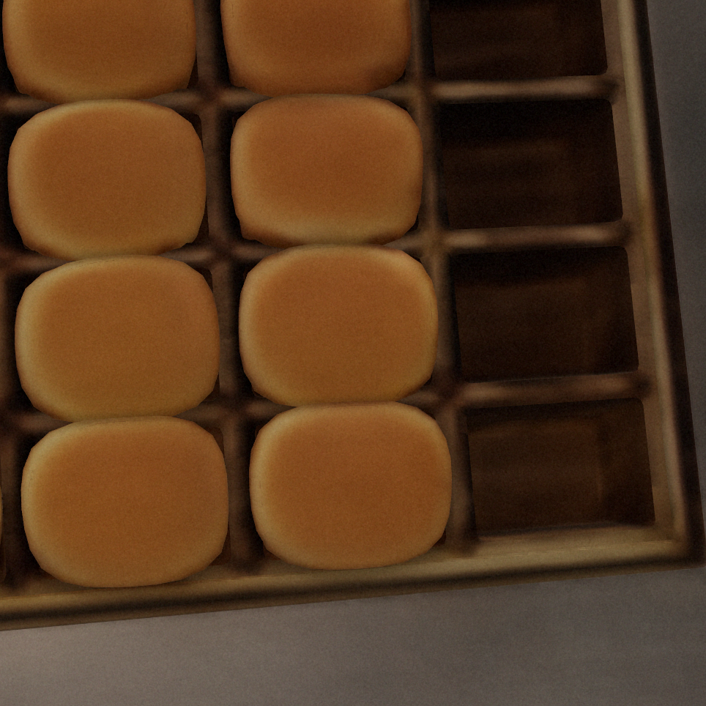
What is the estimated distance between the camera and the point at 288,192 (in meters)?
0.434

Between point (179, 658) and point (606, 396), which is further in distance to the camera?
point (606, 396)

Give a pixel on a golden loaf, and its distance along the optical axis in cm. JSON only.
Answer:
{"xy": [165, 343], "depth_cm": 42.1}

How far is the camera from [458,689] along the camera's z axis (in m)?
0.436

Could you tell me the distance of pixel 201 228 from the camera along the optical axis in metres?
0.456

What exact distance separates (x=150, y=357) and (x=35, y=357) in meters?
0.033

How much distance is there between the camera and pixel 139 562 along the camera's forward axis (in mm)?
415

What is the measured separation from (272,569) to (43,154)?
13.9 cm

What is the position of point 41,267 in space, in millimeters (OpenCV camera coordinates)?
(-93, -25, 432)

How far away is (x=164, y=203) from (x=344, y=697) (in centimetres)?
15.5

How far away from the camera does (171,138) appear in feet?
1.419

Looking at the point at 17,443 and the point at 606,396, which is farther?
the point at 606,396

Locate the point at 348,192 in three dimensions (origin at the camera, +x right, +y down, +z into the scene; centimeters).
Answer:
(-0.1, -4.8, 43.6)

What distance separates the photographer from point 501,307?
19.20 inches

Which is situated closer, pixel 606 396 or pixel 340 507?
pixel 340 507

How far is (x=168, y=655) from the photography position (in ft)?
1.393

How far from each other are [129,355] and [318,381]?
0.056 m

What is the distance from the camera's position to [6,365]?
42.7 cm
